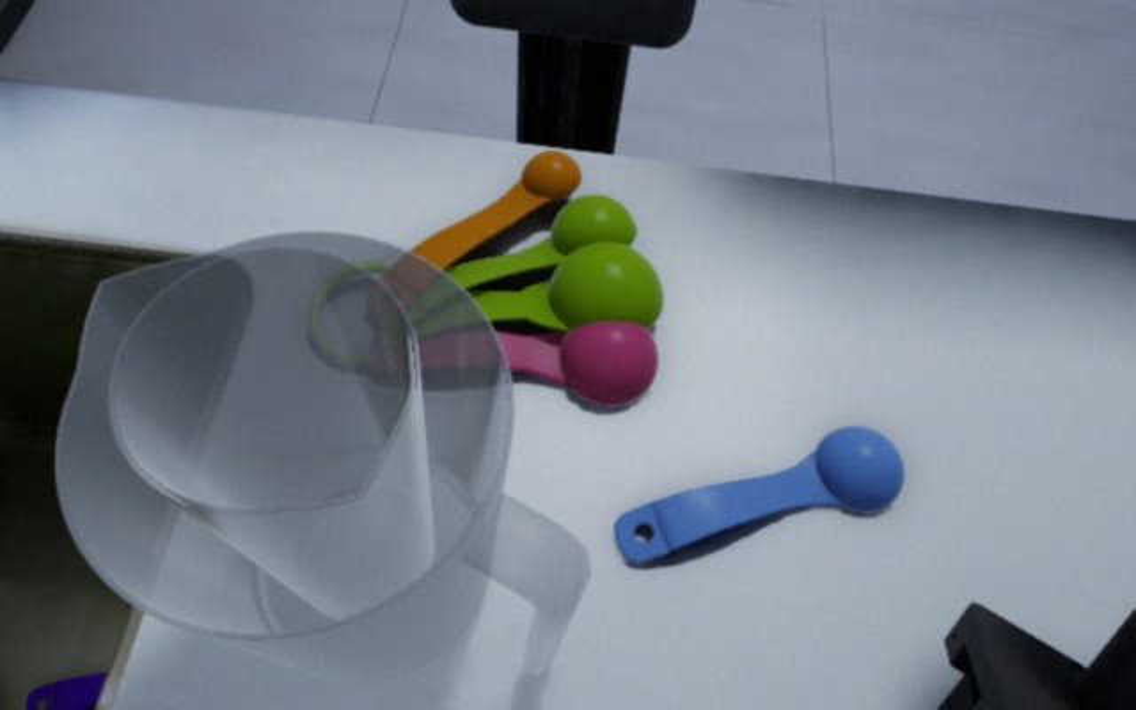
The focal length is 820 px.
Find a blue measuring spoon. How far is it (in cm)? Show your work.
Pixel: (845, 481)
Edges: (616, 522), (903, 459)
Span in the image = √((903 - 616)² + (522 - 459)²) = 294 px
Physical span ≈ 10.6 cm
Depth = focal length · physical span / span in the image = 820 · 10.6 / 294 = 29.6 cm
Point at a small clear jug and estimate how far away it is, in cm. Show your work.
Pixel: (233, 396)
Edges: (152, 299), (431, 505)
Span in the image = √((431 - 152)² + (505 - 299)²) = 347 px
Physical span ≈ 8.1 cm
Depth = focal length · physical span / span in the image = 820 · 8.1 / 347 = 19.1 cm
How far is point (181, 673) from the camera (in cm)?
25.8
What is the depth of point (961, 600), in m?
0.285
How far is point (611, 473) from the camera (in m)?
0.299
